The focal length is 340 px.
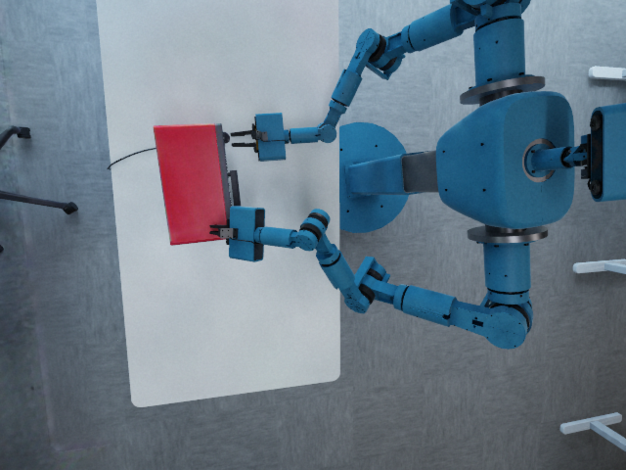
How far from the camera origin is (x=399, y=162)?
1.186 m

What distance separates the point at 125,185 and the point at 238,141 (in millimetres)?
390

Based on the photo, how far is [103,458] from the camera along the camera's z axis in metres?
1.906

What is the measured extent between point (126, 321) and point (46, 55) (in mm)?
1382

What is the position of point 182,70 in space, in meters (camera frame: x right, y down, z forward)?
(-0.421, -0.532, 1.107)

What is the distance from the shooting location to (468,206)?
834 millimetres

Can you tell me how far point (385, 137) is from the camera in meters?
1.746

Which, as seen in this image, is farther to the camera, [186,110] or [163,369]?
[163,369]

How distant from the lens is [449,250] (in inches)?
88.19

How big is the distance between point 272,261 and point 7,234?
1.413 meters

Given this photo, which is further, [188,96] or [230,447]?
[230,447]

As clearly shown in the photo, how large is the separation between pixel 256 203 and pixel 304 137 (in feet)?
0.951

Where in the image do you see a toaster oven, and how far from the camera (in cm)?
(182, 180), 95.9 cm

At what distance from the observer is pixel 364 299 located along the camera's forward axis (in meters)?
0.992

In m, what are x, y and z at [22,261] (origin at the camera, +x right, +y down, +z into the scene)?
(-1.444, 0.133, 1.702)

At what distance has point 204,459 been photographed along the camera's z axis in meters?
2.040

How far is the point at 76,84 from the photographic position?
1663 mm

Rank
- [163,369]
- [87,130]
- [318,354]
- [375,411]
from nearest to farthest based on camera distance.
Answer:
[163,369] → [318,354] → [87,130] → [375,411]
